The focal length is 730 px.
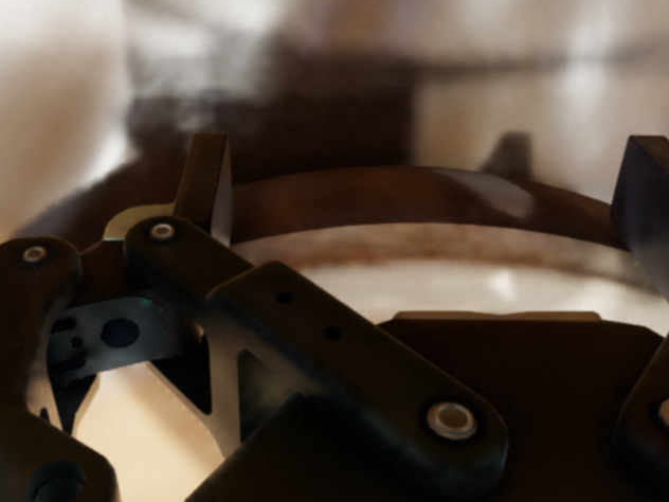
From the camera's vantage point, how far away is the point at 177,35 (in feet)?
0.634

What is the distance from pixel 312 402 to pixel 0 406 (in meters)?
0.036

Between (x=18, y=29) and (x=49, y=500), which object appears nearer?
(x=49, y=500)

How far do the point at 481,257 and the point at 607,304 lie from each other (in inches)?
1.12

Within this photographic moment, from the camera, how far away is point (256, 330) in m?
0.090

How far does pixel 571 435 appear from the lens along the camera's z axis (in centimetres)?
8.4

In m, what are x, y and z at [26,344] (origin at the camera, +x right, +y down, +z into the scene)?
(-0.039, 0.012, 0.091)

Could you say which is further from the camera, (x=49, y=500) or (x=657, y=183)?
(x=657, y=183)

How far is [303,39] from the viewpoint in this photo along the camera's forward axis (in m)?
0.194

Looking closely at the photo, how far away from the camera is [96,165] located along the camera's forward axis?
0.203 m

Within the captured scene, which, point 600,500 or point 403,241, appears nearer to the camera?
point 600,500

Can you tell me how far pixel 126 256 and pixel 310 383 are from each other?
0.043 metres

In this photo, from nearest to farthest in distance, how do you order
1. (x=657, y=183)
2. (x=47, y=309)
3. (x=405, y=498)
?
(x=405, y=498), (x=47, y=309), (x=657, y=183)

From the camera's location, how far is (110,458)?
159mm

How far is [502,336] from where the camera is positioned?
0.324 ft

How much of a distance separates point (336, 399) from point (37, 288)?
0.156 ft

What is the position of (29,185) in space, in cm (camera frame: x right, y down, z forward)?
(-8.7, -1.9, 20.5)

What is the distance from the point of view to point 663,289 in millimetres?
144

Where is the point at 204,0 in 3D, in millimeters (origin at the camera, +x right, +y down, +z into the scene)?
(-35, -67, 191)

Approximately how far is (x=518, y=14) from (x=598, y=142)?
4.3 centimetres

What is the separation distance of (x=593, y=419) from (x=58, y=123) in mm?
165

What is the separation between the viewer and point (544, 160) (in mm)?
208

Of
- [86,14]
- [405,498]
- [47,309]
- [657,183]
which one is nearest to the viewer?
[405,498]
